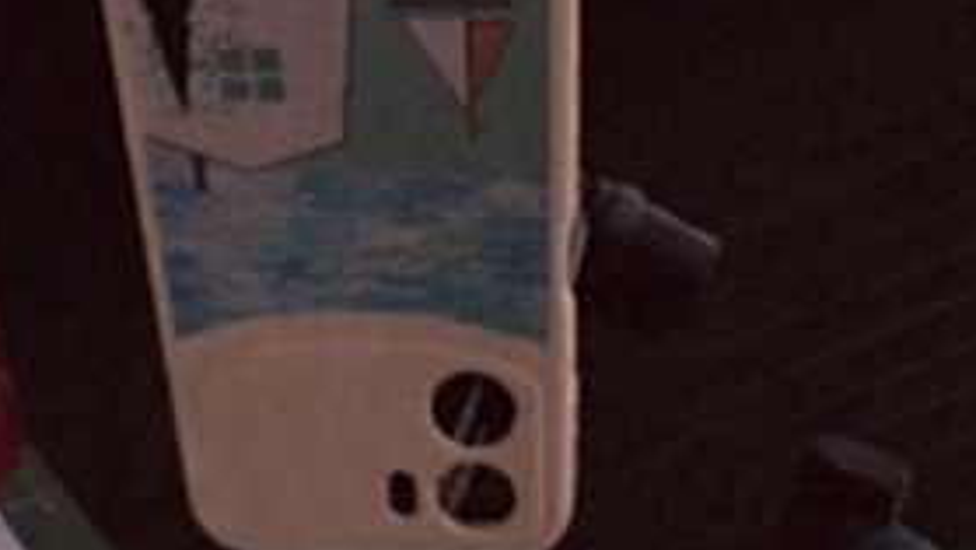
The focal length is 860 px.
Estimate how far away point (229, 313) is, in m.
0.165
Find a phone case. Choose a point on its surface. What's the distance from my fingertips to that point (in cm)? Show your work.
Where the fingertips would meet: pixel (522, 357), depth ~ 7.5 cm
Phone case: pixel (309, 232), depth ~ 15.8 cm
Forward = object depth - fingertip depth = 15.8 - 7.5 = 8.3 cm
Right of the fingertips ~ -4.1 cm
Down from the fingertips ~ -1.7 cm
Distance = sqrt(forward**2 + right**2 + down**2) = sqrt(8.3**2 + (-4.1)**2 + (-1.7)**2) = 9.4 cm
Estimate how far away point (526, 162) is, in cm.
15.1
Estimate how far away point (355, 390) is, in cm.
16.8
